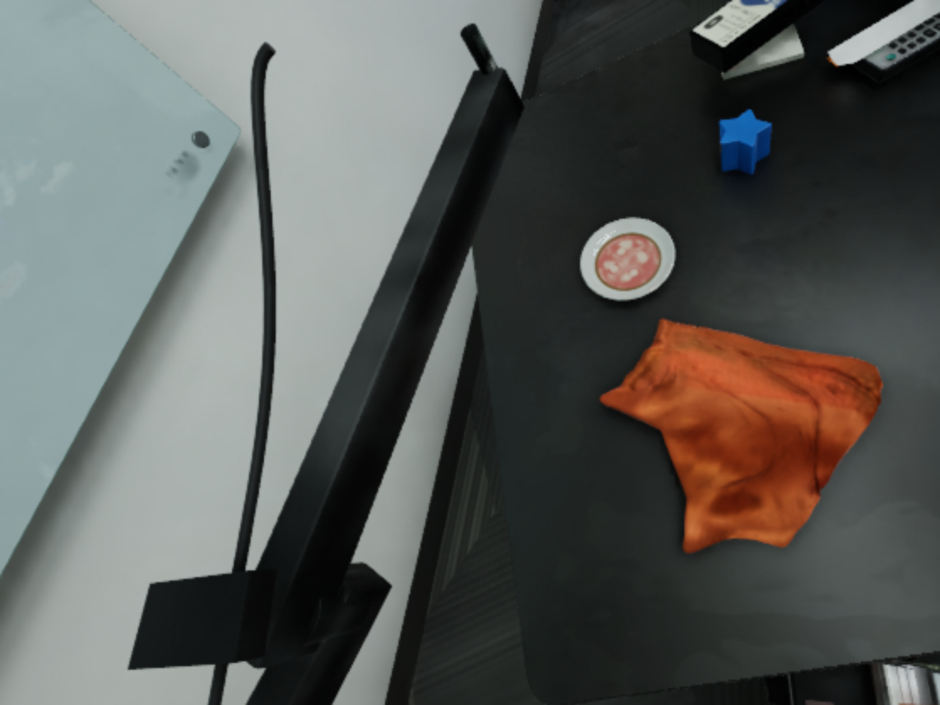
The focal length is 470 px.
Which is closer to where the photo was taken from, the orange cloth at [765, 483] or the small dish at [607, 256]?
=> the orange cloth
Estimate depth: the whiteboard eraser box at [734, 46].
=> roughly 45.6cm
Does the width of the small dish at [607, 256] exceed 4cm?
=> yep
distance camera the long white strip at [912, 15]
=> roughly 42.9cm
